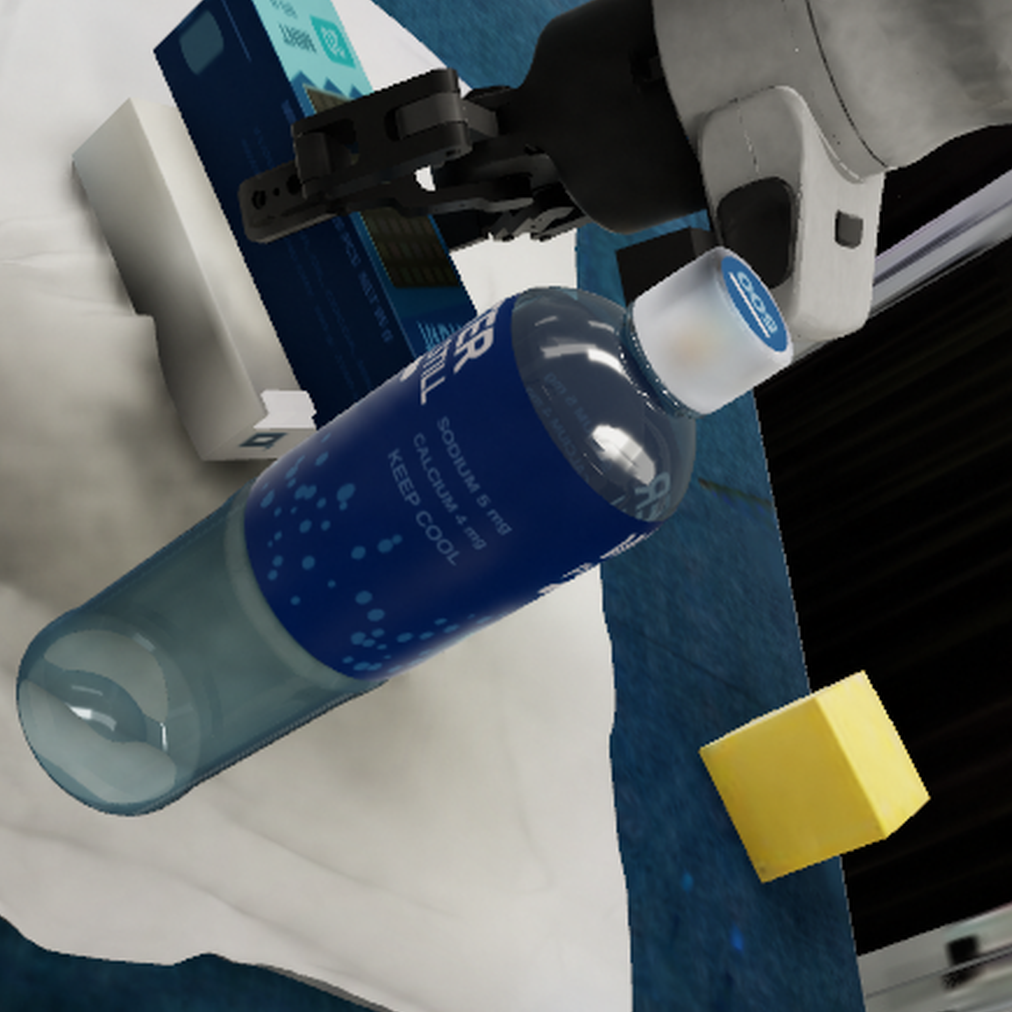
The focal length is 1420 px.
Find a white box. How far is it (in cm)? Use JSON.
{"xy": [182, 278], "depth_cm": 51.1}
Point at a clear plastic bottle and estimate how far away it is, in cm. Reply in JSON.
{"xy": [147, 694], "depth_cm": 37.1}
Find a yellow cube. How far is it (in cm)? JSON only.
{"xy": [801, 764], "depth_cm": 67.0}
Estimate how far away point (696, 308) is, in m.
0.299
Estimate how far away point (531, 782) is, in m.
0.579
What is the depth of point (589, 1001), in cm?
54.8
